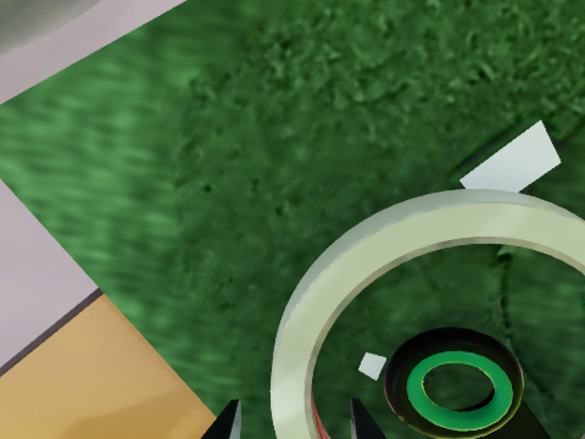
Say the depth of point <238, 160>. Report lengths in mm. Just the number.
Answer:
146
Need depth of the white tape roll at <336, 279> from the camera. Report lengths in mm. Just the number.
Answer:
142
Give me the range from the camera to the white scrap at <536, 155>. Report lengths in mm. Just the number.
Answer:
143
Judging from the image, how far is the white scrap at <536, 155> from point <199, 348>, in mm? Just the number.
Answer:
95
